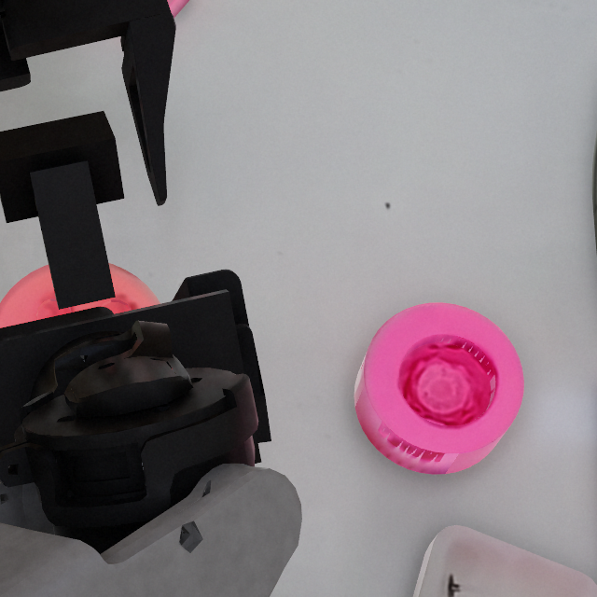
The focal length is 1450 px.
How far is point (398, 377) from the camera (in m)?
0.677
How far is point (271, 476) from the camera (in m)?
0.371
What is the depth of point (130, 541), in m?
0.350
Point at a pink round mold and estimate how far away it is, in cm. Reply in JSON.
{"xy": [425, 361], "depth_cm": 69.1}
